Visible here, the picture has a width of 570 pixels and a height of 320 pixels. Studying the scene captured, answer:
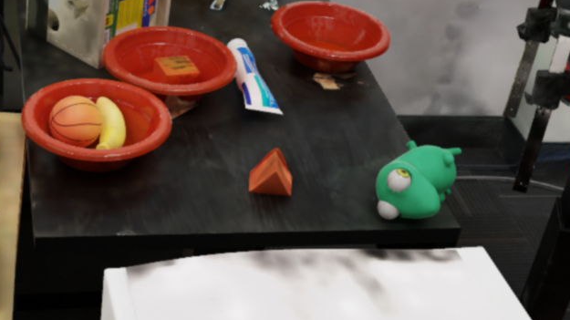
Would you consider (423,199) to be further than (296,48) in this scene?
No

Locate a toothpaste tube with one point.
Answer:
(264, 102)

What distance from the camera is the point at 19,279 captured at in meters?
2.199

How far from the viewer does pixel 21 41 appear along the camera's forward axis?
1.501 m

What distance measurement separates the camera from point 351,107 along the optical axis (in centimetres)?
149.1

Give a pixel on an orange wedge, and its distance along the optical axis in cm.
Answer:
[277,175], 126.6 cm

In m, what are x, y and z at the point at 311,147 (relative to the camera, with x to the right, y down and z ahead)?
(0.034, -0.016, 1.390)

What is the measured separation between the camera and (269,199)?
50.40 inches

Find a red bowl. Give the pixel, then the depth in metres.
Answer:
[331, 36], 1.639 metres

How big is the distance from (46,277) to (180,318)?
1.668 metres

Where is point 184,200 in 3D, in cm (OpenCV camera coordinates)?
(-11.6, 4.6, 125.2)

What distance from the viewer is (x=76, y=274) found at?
223.8 cm

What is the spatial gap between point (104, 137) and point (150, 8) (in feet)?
1.015

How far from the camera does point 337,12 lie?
1636 millimetres

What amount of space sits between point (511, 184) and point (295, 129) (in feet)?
4.892

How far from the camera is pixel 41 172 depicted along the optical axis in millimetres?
1254

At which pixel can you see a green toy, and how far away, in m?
(410, 185), 1.250 m

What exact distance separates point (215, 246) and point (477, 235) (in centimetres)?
146.2

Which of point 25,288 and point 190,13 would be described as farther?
point 25,288

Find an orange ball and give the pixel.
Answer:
[77, 111]

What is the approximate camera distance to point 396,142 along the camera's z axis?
143.1cm

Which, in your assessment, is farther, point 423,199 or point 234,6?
point 234,6
